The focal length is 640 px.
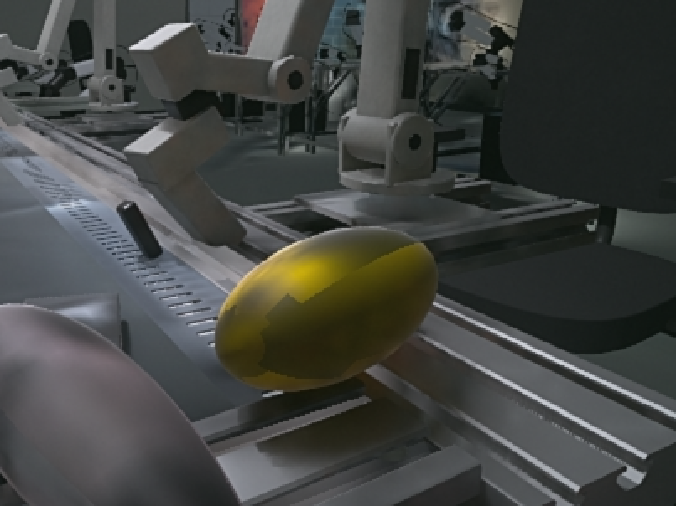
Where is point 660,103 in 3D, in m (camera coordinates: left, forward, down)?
(-0.587, 1.302, -0.290)

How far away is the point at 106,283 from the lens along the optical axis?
315 millimetres

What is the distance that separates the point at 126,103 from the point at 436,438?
0.933 m

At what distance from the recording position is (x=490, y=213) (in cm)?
47.8

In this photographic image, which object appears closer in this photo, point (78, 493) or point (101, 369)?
point (78, 493)

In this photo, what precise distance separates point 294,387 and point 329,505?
35 millimetres

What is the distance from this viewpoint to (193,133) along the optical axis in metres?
0.349

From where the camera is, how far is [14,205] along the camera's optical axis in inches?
17.90

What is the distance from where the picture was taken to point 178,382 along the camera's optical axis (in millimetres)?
230

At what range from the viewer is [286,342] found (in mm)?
179

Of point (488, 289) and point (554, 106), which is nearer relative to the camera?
point (488, 289)

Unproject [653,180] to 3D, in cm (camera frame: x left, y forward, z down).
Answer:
(-57.7, 132.0, -14.6)

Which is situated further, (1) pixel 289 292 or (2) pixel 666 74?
(2) pixel 666 74

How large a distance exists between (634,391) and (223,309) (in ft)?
0.482

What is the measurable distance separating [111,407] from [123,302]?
0.524 ft

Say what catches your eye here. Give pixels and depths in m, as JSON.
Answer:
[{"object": "grey ellipsoid", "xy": [22, 387], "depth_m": 0.148}, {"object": "yellow ellipsoid", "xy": [294, 325], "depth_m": 0.179}]

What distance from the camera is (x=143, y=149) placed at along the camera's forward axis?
0.336 meters

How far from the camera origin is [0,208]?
44.4 centimetres
